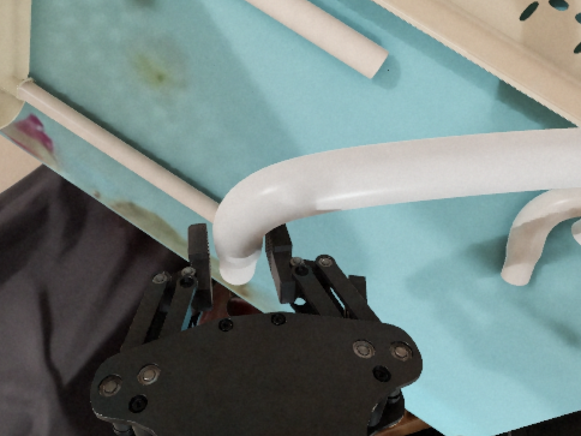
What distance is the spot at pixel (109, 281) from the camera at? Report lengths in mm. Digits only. 650
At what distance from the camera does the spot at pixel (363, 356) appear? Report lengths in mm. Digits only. 115
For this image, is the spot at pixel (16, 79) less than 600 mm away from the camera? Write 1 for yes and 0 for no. 1
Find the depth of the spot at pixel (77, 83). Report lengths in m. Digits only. 0.341
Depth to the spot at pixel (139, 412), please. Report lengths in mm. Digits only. 98
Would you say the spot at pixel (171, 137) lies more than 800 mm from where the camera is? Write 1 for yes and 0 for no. 0
